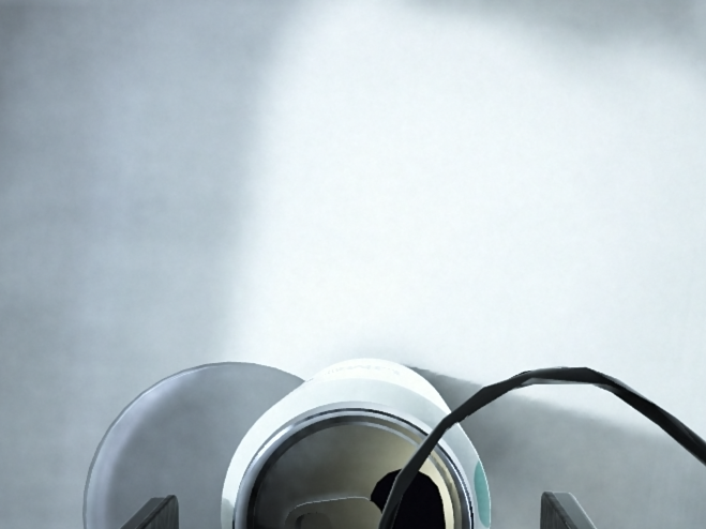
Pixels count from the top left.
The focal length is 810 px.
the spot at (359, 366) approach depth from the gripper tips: 0.044m.
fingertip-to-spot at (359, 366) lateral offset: Left by 0.003m.
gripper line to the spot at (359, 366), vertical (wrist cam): Up by 0.032m.
